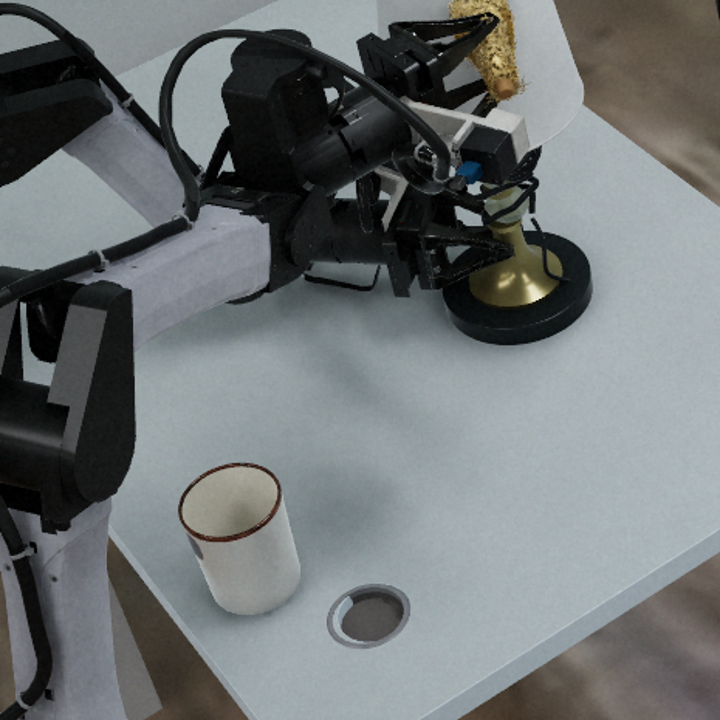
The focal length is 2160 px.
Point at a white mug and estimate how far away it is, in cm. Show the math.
Location: (219, 519)
Edges: (218, 467), (266, 611)
Span in the image = √((266 − 218)² + (611 − 467)²) = 152 px
Actual span ≈ 11.5 cm
Depth = focal length × actual span / span in the image = 2160 × 11.5 / 152 = 163.4 cm
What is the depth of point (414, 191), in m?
1.874
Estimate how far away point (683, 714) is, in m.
2.492
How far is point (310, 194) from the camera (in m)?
1.477
